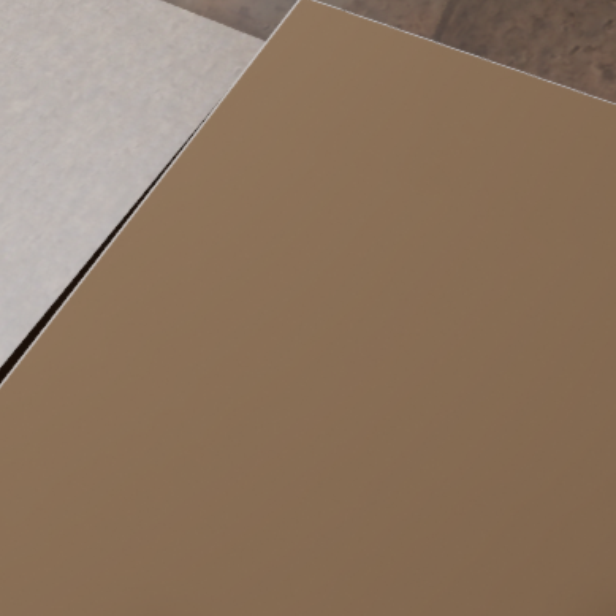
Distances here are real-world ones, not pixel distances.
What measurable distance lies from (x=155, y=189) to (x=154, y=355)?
5.3cm

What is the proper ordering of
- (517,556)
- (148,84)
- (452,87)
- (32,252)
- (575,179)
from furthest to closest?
1. (148,84)
2. (32,252)
3. (452,87)
4. (575,179)
5. (517,556)

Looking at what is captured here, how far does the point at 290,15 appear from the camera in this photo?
31.6cm

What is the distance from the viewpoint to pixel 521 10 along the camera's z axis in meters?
0.459

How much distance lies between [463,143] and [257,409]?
96 mm

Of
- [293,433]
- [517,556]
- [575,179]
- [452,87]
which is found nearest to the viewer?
[517,556]

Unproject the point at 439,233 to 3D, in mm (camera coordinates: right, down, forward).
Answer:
(35, -20, 270)

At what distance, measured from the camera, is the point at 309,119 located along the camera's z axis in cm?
29.5

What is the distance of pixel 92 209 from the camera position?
0.414 m

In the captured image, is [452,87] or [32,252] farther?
[32,252]

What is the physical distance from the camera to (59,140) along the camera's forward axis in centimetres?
43.4

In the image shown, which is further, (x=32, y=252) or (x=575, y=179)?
(x=32, y=252)

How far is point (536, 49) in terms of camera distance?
446mm

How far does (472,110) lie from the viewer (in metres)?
0.288

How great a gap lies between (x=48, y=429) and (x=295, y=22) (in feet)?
0.479

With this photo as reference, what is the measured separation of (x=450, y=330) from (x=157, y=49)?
10.00 inches

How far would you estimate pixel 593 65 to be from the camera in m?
0.438

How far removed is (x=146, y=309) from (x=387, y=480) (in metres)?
0.080

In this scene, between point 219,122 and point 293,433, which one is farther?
point 219,122

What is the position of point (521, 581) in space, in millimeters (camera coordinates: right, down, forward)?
(47, 60, 223)

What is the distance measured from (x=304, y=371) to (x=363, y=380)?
1.5 cm

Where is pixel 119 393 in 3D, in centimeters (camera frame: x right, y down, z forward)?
(-4.8, 2.2, 25.9)

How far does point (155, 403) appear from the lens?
25.6 cm
